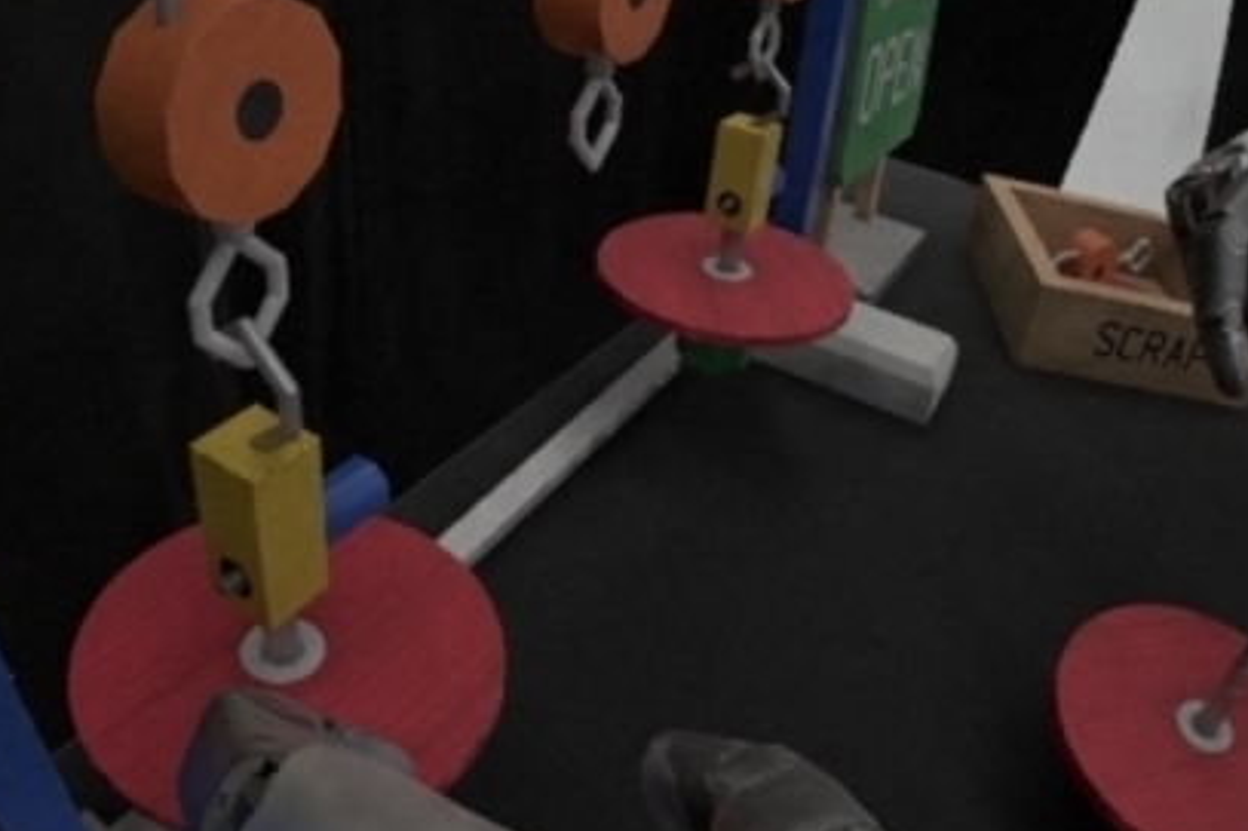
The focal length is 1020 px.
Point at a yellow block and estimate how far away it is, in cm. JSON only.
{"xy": [280, 464], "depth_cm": 22.3}
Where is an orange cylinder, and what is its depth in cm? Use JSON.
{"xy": [256, 124], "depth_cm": 17.7}
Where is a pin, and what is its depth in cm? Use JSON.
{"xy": [341, 489], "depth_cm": 26.2}
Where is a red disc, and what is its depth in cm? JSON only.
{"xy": [1203, 786], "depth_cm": 28.0}
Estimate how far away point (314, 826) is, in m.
0.070
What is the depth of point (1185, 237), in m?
0.365
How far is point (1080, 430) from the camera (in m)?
0.532
